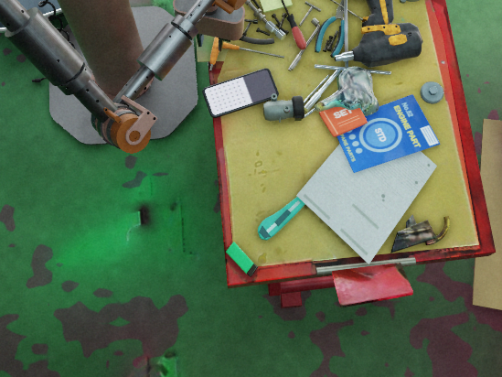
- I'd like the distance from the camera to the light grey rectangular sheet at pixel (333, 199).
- about 1.61 m
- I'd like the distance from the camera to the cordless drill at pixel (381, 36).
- about 1.69 m
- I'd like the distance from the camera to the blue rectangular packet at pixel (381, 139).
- about 1.66 m
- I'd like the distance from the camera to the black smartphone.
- about 1.70 m
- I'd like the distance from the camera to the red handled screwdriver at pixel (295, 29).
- about 1.73 m
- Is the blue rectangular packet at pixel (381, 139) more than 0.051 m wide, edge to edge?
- yes
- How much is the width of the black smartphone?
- about 0.08 m
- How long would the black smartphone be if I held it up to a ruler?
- about 0.16 m
